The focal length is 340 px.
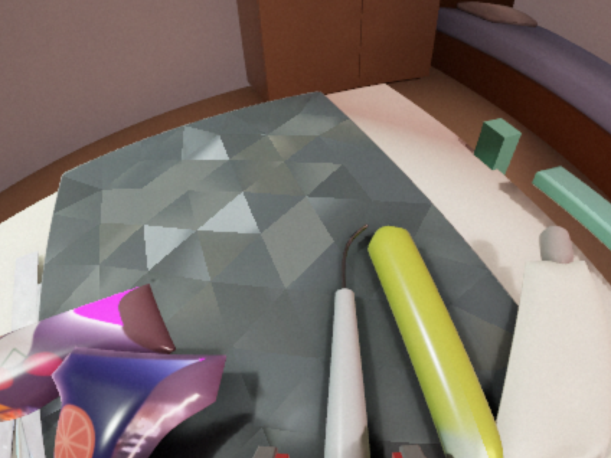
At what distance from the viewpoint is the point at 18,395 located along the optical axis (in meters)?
0.084

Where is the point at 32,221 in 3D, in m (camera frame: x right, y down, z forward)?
(-0.237, -0.012, 0.228)

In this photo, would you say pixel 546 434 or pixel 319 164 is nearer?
pixel 546 434

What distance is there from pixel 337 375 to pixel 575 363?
8.2 cm

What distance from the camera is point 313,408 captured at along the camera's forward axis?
95 millimetres

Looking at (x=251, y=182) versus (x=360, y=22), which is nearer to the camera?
(x=251, y=182)

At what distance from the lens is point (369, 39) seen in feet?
5.466

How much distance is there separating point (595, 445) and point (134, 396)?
141 mm

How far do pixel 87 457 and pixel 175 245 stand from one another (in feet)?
0.312

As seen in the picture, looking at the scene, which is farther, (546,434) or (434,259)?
(434,259)

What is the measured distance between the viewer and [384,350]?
106mm

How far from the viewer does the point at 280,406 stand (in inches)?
3.78

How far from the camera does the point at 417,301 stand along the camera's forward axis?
0.102 meters

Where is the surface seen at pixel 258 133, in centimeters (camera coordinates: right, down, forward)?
(-2.8, -5.7, 19.6)

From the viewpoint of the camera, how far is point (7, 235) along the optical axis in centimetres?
22.0

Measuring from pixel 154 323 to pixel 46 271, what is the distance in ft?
0.277

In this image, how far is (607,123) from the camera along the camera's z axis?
1157 millimetres

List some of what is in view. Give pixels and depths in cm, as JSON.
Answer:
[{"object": "purple packet", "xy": [25, 355], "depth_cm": 9.5}, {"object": "crimped white tube", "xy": [559, 366], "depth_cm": 8.1}, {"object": "white strip", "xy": [28, 280], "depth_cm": 17.8}]
